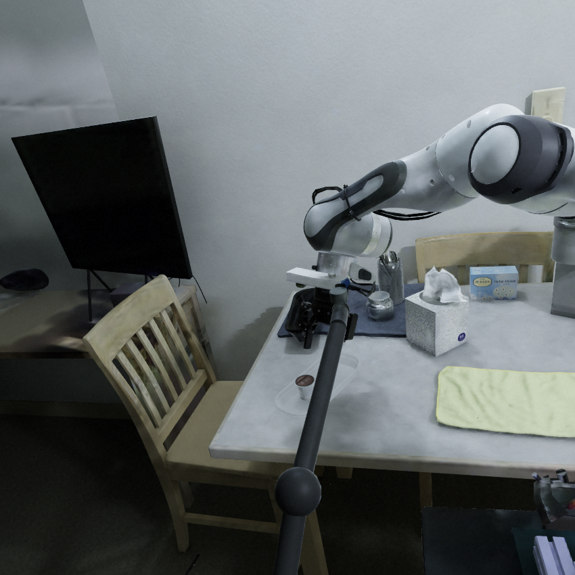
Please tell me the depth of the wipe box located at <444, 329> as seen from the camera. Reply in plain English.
I'd estimate 1.12m.
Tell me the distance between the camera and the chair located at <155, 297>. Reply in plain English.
Around 1.54m.
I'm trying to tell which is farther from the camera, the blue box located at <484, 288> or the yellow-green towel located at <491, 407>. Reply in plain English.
My answer is the blue box.
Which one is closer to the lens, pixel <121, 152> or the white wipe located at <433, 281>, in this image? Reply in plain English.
It looks like the white wipe located at <433, 281> is nearer.
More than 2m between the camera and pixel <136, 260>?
Nope.
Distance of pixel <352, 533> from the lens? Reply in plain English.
Pixel <352, 533> sits about 1.55m away.
